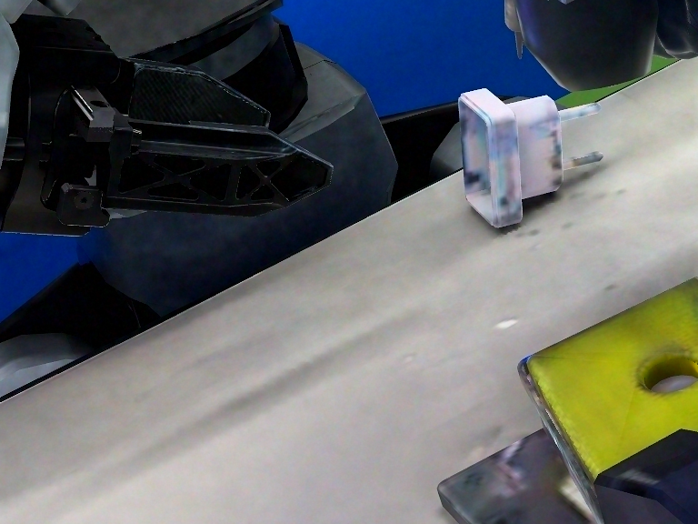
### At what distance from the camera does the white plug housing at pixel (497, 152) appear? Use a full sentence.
The distance from the camera to the white plug housing at pixel (497, 152) is 73.2 cm.

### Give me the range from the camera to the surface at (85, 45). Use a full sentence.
Seen from the camera, the surface at (85, 45) lies at a depth of 65.3 cm.

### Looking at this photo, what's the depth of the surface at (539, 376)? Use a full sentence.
In camera coordinates, the surface at (539, 376) has a depth of 61.2 cm.

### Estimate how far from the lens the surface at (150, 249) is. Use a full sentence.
The surface at (150, 249) appears at a camera distance of 84.5 cm.

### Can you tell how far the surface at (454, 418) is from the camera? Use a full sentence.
The camera is separated from the surface at (454, 418) by 66.3 cm.

